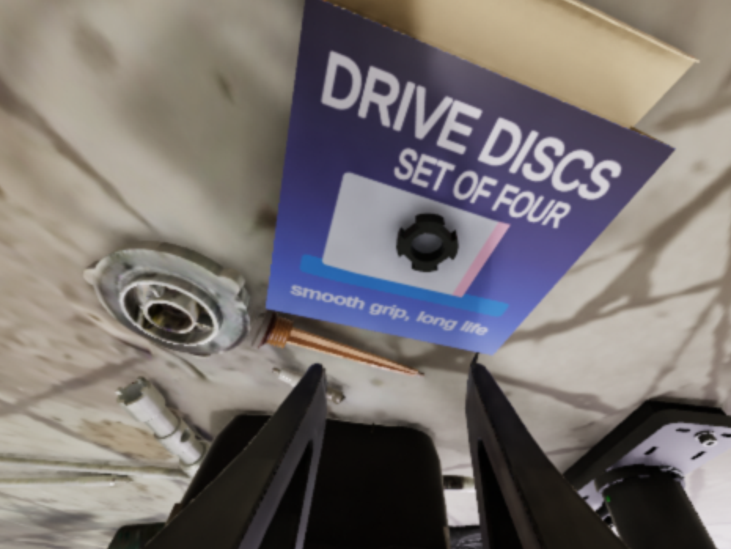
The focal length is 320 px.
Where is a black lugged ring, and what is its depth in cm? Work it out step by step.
Location: (404, 243)
Edge pixels: (407, 259), (445, 228)
Span in pixels = √((445 - 407)² + (259 - 228)²) = 49 px
Real span ≈ 2.0 cm
Depth = focal length · real span / span in pixels = 320 · 2.0 / 49 = 13.1 cm
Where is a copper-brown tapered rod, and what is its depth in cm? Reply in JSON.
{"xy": [266, 332], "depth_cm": 18.6}
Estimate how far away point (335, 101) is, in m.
0.105
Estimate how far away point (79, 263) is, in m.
0.189
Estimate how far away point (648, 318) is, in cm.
20.1
